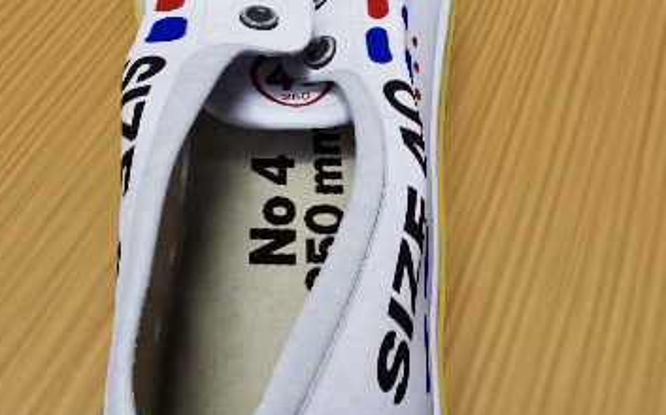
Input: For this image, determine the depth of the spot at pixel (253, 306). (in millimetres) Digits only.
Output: 163
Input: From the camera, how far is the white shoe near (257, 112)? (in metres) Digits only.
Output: 0.170
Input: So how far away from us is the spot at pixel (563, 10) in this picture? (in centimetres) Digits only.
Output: 24.4
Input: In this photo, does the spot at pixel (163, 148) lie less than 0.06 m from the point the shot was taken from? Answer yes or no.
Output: no
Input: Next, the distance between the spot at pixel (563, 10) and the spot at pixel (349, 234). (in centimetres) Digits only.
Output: 15.4
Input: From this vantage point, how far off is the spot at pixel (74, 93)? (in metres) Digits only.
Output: 0.222
